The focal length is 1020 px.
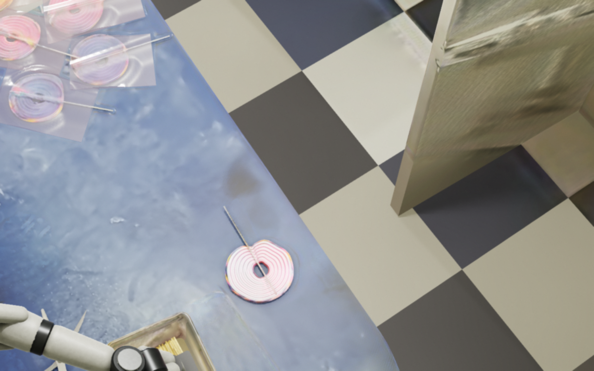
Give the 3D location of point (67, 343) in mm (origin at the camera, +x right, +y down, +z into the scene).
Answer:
(-411, 285, 1835)

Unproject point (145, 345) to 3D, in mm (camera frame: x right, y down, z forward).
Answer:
(-317, 337, 2144)

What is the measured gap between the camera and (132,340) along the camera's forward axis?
209.1 centimetres

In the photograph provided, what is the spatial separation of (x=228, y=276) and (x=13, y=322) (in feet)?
1.81

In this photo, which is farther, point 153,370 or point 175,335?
point 175,335

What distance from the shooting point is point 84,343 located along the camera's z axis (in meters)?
1.85

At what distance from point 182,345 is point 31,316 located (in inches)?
16.57

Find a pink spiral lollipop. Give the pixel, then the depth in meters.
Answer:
(279,280), 2.238 meters

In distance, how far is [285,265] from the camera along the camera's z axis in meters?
2.25

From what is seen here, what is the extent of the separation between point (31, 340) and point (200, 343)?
1.233 ft

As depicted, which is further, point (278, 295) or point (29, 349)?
point (278, 295)

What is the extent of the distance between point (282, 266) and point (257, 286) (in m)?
0.07

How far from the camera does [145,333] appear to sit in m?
2.10

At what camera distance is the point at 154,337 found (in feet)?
6.99

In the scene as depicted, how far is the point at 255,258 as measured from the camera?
2253 millimetres

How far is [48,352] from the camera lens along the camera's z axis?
6.016 ft

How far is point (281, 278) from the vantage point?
2.24m

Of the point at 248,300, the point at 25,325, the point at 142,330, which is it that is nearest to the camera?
the point at 25,325
